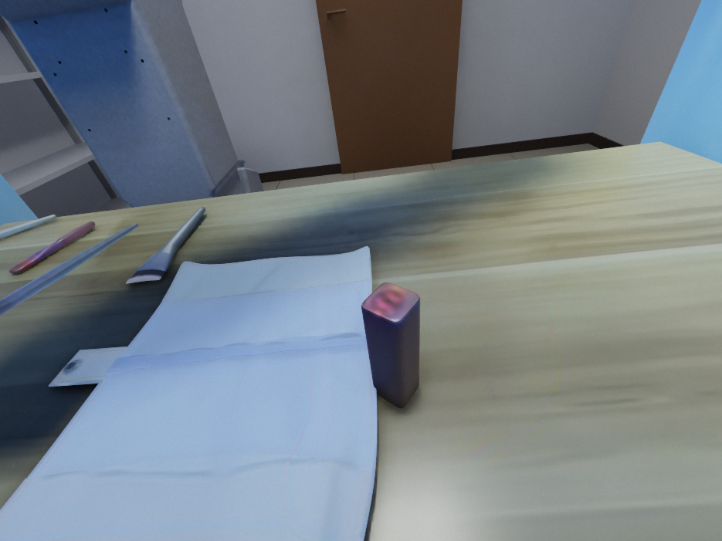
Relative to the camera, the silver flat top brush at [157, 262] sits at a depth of 32 centimetres.
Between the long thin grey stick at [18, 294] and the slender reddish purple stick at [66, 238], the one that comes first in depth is the long thin grey stick.
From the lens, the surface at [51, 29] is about 42 centimetres away.
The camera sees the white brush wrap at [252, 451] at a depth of 16 centimetres.
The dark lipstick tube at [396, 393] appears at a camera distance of 17 centimetres.
